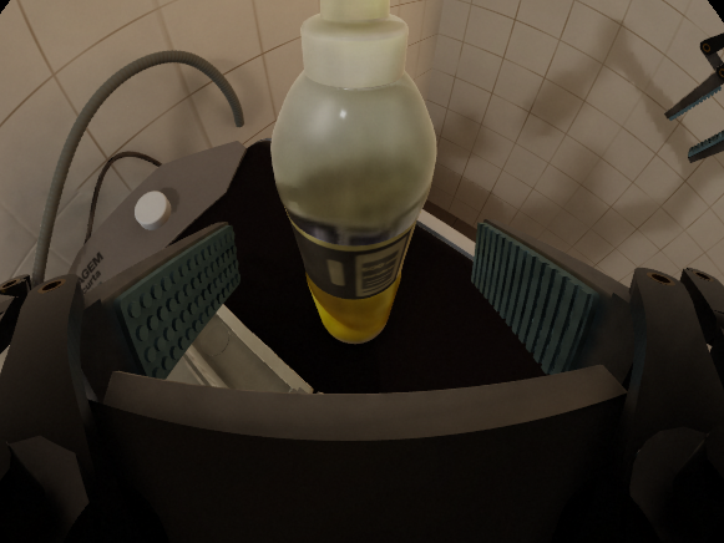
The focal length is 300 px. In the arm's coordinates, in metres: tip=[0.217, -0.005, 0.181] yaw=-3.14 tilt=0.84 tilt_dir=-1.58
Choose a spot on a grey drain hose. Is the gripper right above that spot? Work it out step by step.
Grey drain hose: at (56, 193)
Spot straight below the gripper: (355, 340)
Offset right in the image ≈ -0.310 m
Offset up in the image ≈ 0.102 m
Image right, in the arm's axes = (cos(yaw), sin(yaw)) = (cos(-3.14), sin(-3.14)) = (-1.000, -0.002)
Image up, in the arm's axes = (-sin(yaw), cos(yaw)) = (0.002, -1.000)
Move = offset right × image right + offset up × image up = -0.310 × (-1.000, -0.002) + 0.102 × (0.002, -1.000) = (0.310, -0.101) m
Goal = tip + move = (0.217, -0.005) + (0.310, -0.101) = (0.527, -0.106) m
Length of the move = √(0.310² + (-0.101)²) = 0.326 m
Lined up (within 0.02 m)? 0.326 ≥ 0.02, so no
